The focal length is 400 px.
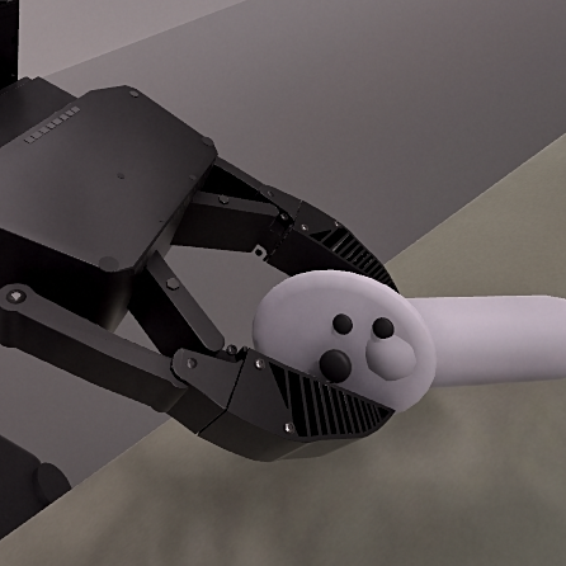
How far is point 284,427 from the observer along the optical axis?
4.82 inches

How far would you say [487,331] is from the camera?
5.45 inches

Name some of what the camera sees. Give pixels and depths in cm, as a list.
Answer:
- white game controller (434, 343): 13.9 cm

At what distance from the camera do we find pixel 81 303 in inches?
4.85

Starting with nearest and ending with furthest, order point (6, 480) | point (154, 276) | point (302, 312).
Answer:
1. point (154, 276)
2. point (302, 312)
3. point (6, 480)

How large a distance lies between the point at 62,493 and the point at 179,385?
83.8 centimetres

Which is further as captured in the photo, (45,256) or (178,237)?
(178,237)

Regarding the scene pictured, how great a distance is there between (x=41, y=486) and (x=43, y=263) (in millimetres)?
797

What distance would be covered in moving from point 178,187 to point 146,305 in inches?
1.63

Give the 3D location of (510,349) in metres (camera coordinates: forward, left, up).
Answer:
(0.137, -0.083, -0.024)

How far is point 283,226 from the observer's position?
7.18 inches

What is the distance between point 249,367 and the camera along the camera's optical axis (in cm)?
12.8

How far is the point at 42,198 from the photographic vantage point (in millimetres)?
112

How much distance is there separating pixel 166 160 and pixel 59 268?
0.172 feet

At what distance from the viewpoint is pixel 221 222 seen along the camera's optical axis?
16.7 cm

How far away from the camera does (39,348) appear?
121 millimetres

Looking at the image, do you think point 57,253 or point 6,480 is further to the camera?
point 6,480

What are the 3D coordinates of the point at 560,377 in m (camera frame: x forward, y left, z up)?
(0.142, -0.106, -0.036)
